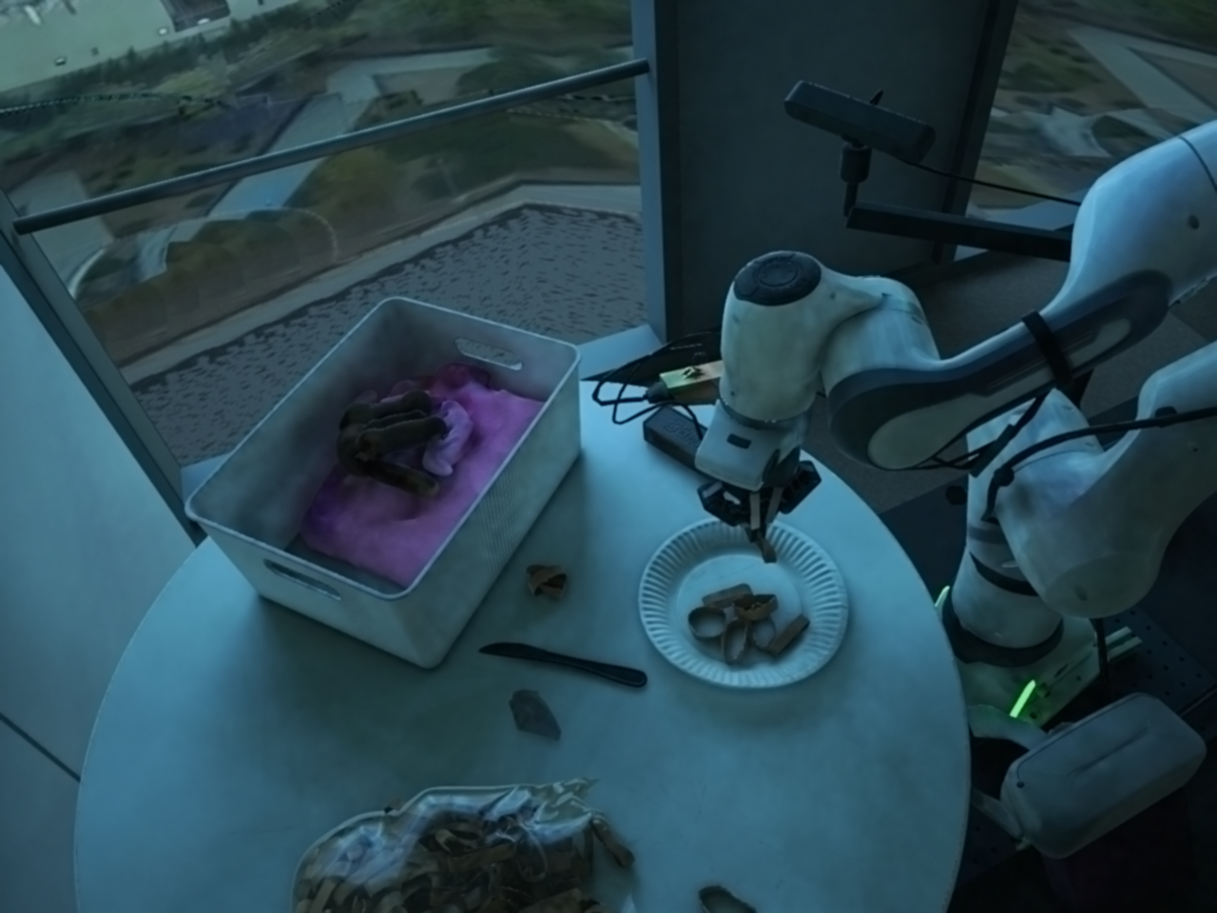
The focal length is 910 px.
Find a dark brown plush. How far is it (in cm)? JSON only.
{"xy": [363, 442], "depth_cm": 102.0}
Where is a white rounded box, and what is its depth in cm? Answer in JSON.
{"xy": [1101, 811], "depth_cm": 81.2}
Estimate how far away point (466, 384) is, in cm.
115.2
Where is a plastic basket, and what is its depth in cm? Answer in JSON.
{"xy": [247, 482], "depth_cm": 102.1}
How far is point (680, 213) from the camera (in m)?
2.482
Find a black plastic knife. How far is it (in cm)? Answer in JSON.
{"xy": [615, 673], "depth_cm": 95.7}
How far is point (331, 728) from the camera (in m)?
0.945
